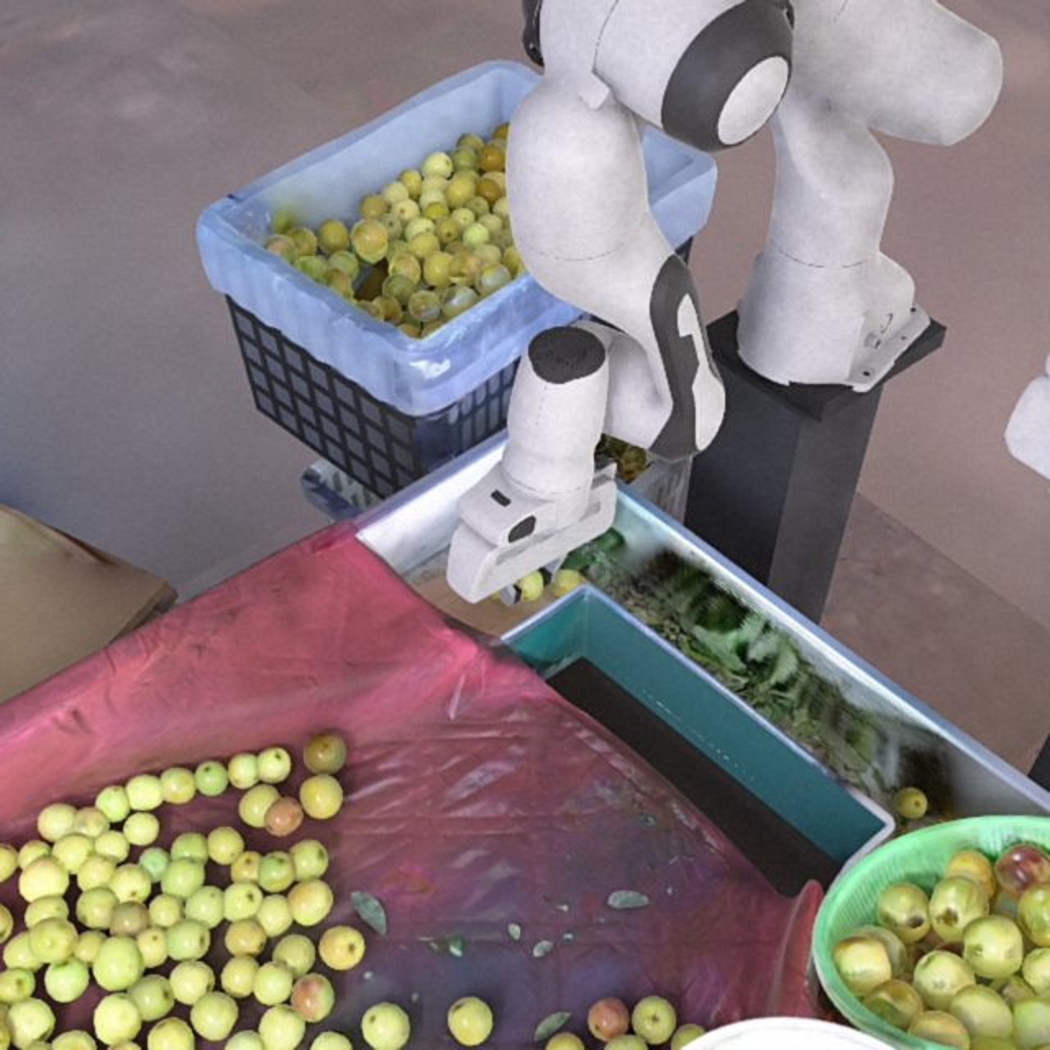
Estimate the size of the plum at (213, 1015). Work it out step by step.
Real size ≈ 3.5 cm
Edge pixels: (194, 1004), (232, 1026)
Size in pixels = √((232 - 194)² + (1026 - 1004)²) = 44 px
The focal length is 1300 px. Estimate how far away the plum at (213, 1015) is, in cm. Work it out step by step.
Depth = focal length · real size / size in pixels = 1300 · 3.5 / 44 = 103.4 cm
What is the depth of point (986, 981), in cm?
106.0
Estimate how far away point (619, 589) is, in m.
1.41
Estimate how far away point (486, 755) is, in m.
1.24
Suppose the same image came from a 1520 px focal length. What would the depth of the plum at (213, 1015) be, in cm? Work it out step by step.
Depth = focal length · real size / size in pixels = 1520 · 3.5 / 44 = 120.9 cm
